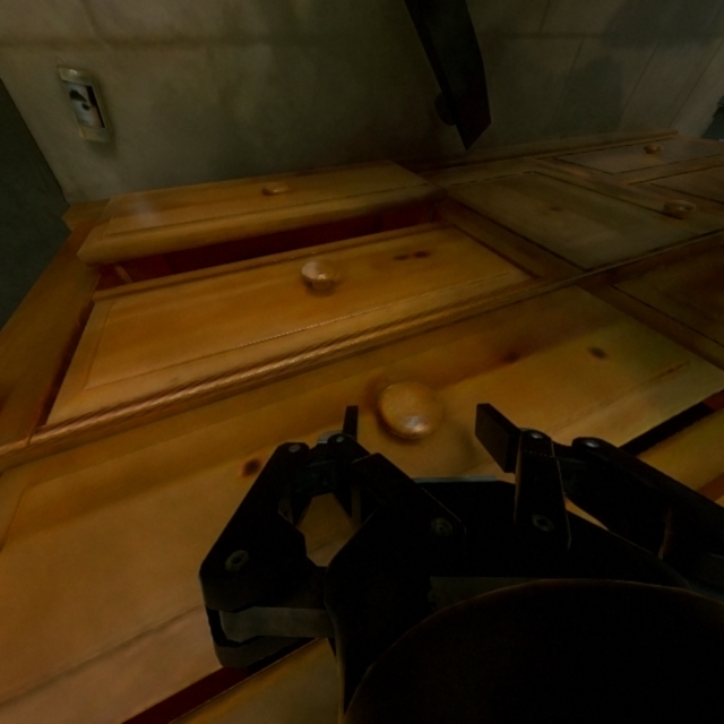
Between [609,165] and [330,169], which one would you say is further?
[609,165]

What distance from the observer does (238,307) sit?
31.7 cm

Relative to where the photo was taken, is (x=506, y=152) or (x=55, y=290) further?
(x=506, y=152)

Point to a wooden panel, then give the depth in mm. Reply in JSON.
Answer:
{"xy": [570, 212], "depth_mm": 493}

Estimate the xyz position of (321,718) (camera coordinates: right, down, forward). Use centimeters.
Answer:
(-1.8, 15.7, 11.9)

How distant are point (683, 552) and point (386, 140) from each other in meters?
0.859

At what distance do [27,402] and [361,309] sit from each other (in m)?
0.312

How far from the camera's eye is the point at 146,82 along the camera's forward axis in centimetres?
47.4

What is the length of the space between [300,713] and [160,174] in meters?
0.806

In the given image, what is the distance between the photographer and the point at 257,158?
0.605 meters

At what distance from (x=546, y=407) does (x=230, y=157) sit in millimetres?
747

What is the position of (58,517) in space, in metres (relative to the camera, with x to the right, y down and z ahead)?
(-0.177, 0.090, 0.157)

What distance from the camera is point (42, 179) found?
50.0cm

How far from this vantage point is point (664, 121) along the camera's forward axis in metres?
0.974

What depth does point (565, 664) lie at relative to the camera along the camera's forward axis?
0.028 m

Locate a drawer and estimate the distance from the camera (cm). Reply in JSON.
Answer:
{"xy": [216, 313], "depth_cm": 30.9}

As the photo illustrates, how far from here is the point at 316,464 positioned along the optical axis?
109mm

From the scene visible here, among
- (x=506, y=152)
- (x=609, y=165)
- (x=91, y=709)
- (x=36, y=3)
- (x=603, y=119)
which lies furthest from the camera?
(x=603, y=119)

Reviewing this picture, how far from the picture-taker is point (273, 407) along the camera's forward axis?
20.3 centimetres
